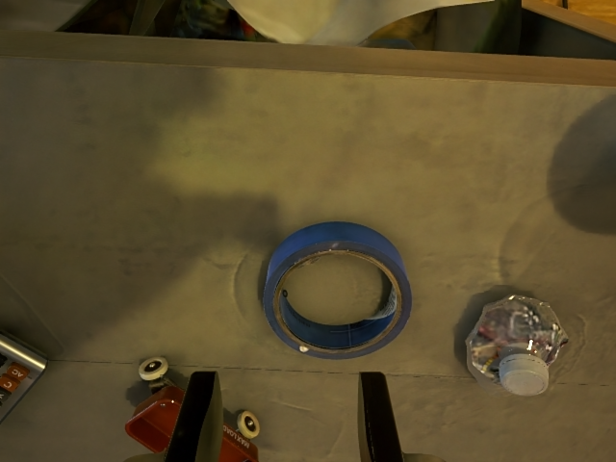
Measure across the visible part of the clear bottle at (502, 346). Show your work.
Physical span ≈ 7.0 cm
Opposite edges: (469, 370), (553, 310)
Span in pixels = √((553 - 469)² + (370 - 310)²) = 103 px
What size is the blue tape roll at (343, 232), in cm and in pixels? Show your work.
Physical span ≈ 9.2 cm
Opposite edges: (264, 290), (410, 290)
Span in pixels = 410 - 264 = 146 px
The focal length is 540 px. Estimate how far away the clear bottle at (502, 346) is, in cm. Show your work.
Distance from the camera = focal length · physical span / span in pixels = 540 · 7.0 / 103 = 36.7 cm
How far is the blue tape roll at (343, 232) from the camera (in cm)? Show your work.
Distance from the camera = focal length · physical span / span in pixels = 540 · 9.2 / 146 = 34.0 cm
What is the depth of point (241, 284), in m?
0.367
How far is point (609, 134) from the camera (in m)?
0.312
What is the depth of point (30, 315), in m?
0.383
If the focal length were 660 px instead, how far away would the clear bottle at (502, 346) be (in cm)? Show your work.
Distance from the camera = focal length · physical span / span in pixels = 660 · 7.0 / 103 = 44.9 cm
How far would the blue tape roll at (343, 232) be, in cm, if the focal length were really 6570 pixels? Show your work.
Distance from the camera = focal length · physical span / span in pixels = 6570 · 9.2 / 146 = 414.0 cm
